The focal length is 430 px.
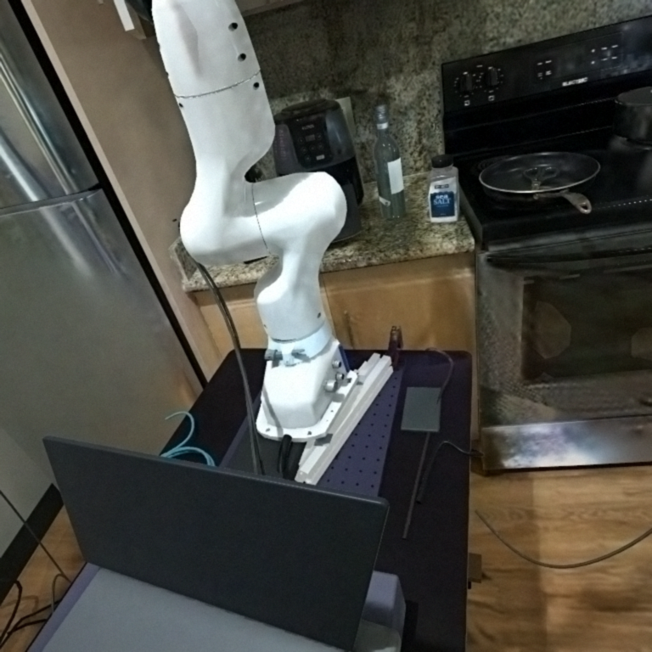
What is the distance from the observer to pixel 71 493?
0.502 meters

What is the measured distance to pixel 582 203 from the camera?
2.711 ft

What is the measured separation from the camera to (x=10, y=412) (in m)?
1.410

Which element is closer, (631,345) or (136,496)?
(136,496)

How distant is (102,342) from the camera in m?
1.197

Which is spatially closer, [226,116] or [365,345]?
[226,116]

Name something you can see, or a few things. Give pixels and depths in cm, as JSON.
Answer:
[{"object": "frying pan", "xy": [582, 172], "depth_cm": 110.9}, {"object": "glass bottle", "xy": [394, 174], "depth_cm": 123.1}]

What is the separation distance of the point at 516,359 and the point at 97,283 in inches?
45.02

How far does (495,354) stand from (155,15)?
109.5cm

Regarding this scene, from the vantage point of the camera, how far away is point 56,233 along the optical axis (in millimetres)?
1011

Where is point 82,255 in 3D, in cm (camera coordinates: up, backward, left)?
(16.8, -103.9, 58.3)

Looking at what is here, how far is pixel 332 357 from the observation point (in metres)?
0.766

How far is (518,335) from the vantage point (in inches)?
46.80

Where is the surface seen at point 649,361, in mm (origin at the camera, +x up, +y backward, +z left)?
(-97, -1198, -894)

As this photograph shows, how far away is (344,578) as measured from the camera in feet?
1.247

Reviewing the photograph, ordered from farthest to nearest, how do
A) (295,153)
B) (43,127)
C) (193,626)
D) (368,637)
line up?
(295,153), (43,127), (193,626), (368,637)

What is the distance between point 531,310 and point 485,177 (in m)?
0.379

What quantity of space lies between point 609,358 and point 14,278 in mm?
1591
